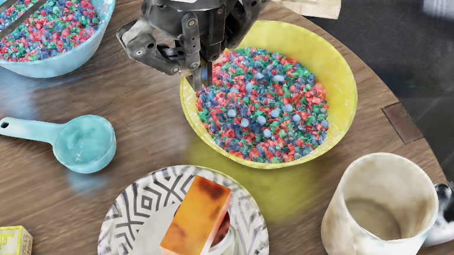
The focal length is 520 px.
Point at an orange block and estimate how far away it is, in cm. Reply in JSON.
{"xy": [211, 199], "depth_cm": 37.3}
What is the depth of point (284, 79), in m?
0.557
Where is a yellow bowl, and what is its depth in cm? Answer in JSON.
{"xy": [343, 107], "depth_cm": 52.0}
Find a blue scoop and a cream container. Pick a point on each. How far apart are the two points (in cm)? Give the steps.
Blue scoop: pixel (77, 147), depth ≈ 54.6 cm
Cream container: pixel (391, 203), depth ≈ 49.5 cm
Gap in the image plane ≈ 32.0 cm
Depth gap = 54.6 - 49.5 = 5.1 cm
Straight-line distance = √(gap in the image plane² + depth gap²) = √(32.0² + 5.1²) = 32.4 cm
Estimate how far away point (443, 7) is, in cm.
206.3
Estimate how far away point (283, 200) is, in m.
0.524
